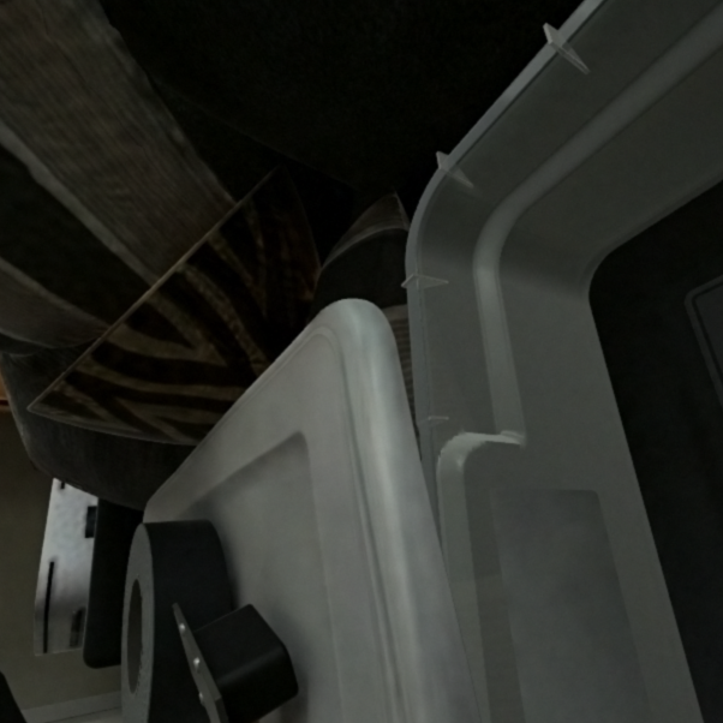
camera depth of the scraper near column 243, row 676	0.21m
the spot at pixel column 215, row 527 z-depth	0.37m
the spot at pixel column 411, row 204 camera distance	0.49m
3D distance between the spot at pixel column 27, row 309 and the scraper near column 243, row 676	0.35m
